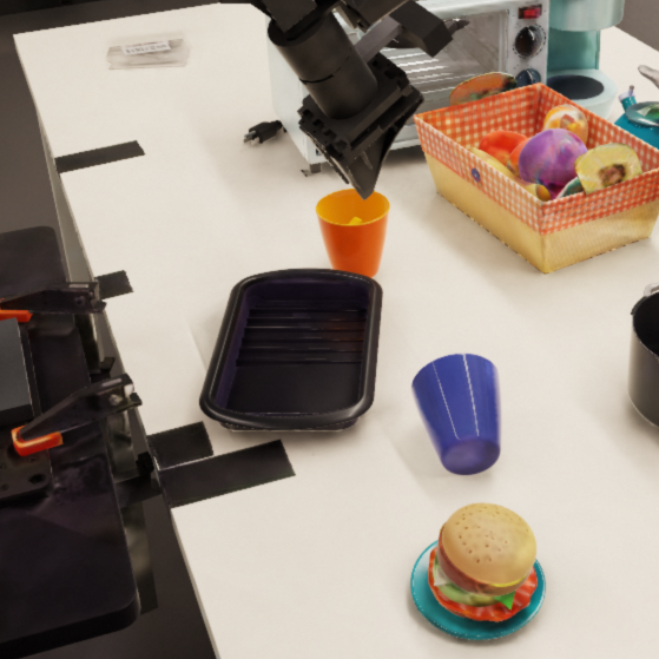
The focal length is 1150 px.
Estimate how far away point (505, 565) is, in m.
0.787
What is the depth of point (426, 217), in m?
1.336
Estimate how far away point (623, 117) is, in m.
1.391
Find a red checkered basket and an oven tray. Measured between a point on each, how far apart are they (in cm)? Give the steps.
Red checkered basket: at (610, 213), depth: about 121.1 cm
Oven tray: at (324, 346), depth: about 111.8 cm
Gap across the image: about 32.4 cm
Depth gap = 121.1 - 111.8 = 9.3 cm
Total distance = sqrt(gap across the image^2 + depth gap^2) = sqrt(32.4^2 + 9.3^2) = 33.7 cm
